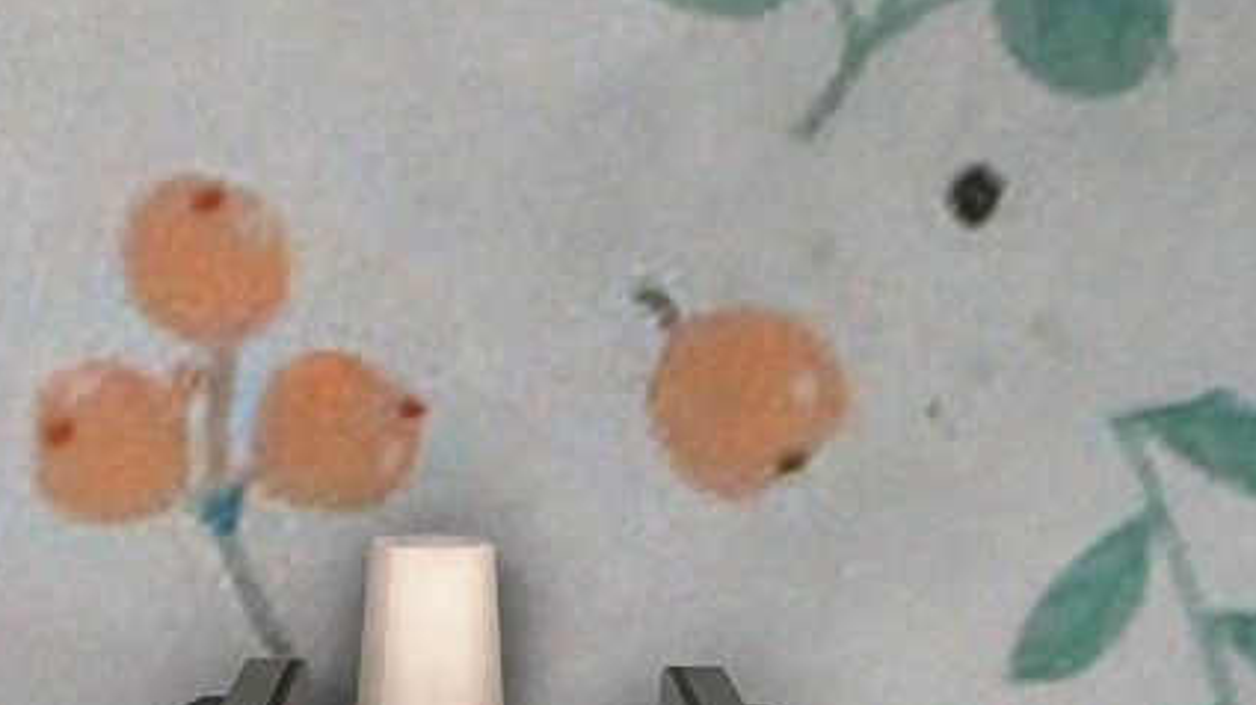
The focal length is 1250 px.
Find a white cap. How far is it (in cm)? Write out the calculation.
Position in the image: (442, 614)
Endpoints: (361, 653), (500, 653)
Size in the image = 500 - 361 = 139 px
True size: about 1.7 cm
Distance from the camera = focal length * true size / size in the image = 1250 * 1.7 / 139 = 15.3 cm
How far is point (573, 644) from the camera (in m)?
0.169
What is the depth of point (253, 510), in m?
0.169
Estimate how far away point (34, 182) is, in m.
0.164
